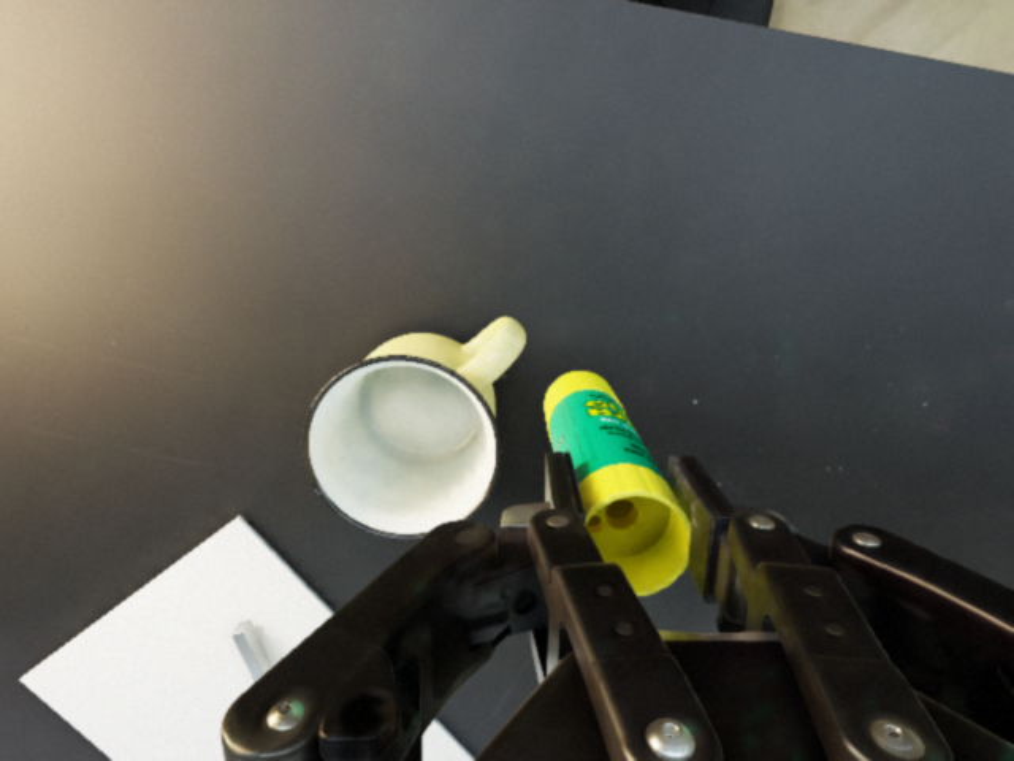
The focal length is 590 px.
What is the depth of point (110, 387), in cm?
37.0
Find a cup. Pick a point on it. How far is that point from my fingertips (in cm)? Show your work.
Where the fingertips would meet: at (616, 486), depth ≈ 16.9 cm
Cup: at (438, 447), depth ≈ 37.3 cm
Forward = object depth - fingertip depth = 37.3 - 16.9 = 20.4 cm
Right of the fingertips ≈ -7.4 cm
Down from the fingertips ≈ 1.2 cm
Total distance = √(forward² + right² + down²) = √(20.4² + (-7.4)² + 1.2²) = 21.7 cm
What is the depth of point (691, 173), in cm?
33.6
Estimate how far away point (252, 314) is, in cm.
35.7
